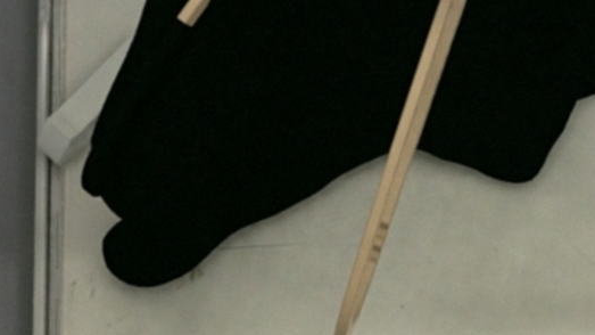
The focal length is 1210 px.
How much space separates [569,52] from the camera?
897 mm

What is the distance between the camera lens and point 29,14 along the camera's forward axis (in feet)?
3.485

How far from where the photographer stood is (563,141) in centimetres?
93.3

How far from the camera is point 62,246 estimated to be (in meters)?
0.947

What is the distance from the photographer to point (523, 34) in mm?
909

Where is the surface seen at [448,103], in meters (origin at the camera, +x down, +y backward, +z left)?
(-0.048, -0.900, -0.113)

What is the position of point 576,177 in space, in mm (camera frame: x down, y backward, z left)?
(7, -926, -213)

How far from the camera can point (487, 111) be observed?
903 millimetres

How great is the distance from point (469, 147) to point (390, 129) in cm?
6.1

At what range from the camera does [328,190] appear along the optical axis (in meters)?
0.939

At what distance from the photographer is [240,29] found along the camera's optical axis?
0.716 meters

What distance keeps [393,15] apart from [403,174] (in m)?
0.168

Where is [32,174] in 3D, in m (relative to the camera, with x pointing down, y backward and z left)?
(0.006, -1.050, 0.229)

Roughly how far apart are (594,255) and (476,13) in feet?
0.666

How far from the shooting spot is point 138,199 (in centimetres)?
73.6

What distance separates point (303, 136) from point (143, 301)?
194 millimetres
